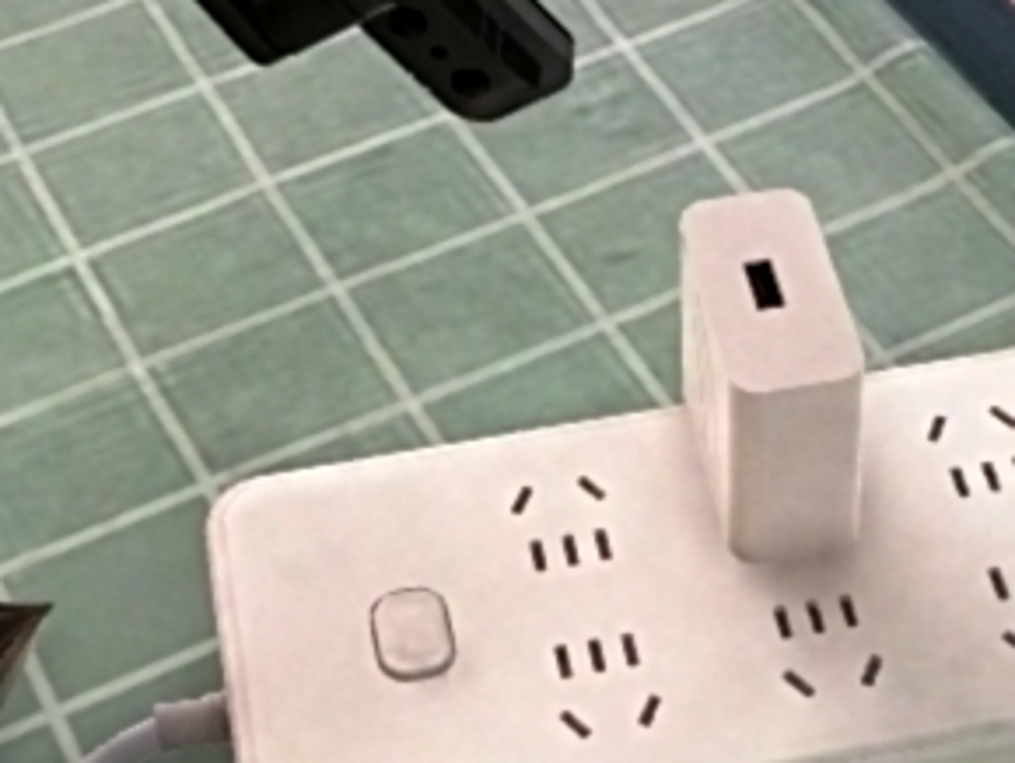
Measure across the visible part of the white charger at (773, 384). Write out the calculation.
True size ≈ 7.0 cm
Endpoints: (769, 189), (777, 559)
Size in the image = √((777 - 769)² + (559 - 189)²) = 370 px
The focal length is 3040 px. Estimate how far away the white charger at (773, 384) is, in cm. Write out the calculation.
Distance from the camera = focal length × true size / size in the image = 3040 × 7.0 / 370 = 57.5 cm
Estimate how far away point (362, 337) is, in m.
0.67
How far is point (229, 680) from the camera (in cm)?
56.7
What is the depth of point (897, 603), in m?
0.57
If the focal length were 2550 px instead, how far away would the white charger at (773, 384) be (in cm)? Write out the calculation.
Distance from the camera = focal length × true size / size in the image = 2550 × 7.0 / 370 = 48.2 cm
